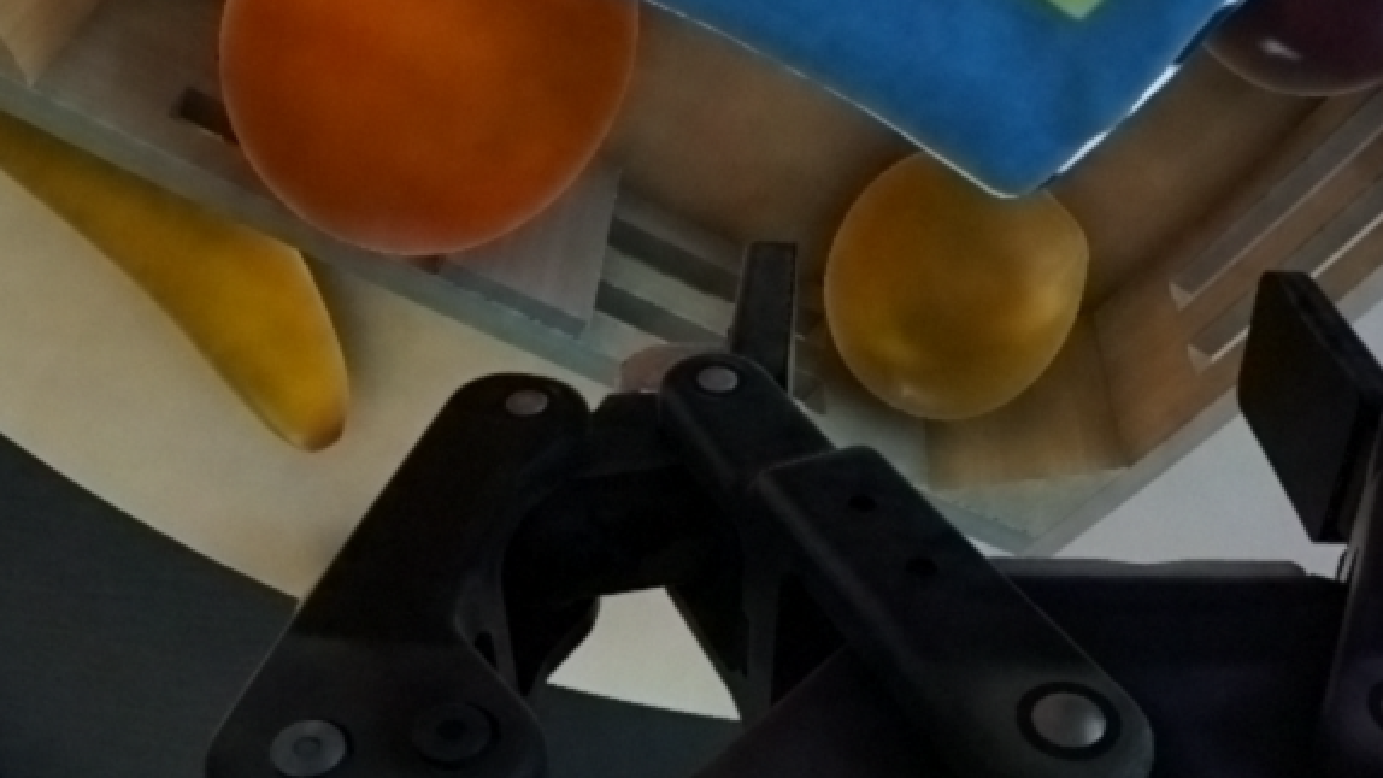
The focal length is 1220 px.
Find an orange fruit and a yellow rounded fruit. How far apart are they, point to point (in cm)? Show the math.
Orange fruit: pixel (362, 61), depth ≈ 16.4 cm
Yellow rounded fruit: pixel (931, 336), depth ≈ 24.3 cm
Gap in the image plane ≈ 9.5 cm
Depth gap = 24.3 − 16.4 = 7.9 cm
Straight-line distance = √(gap in the image plane² + depth gap²) = √(9.5² + 7.9²) = 12.4 cm
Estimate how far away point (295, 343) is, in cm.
26.9
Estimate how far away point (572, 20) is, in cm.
17.9
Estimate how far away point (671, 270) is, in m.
0.273
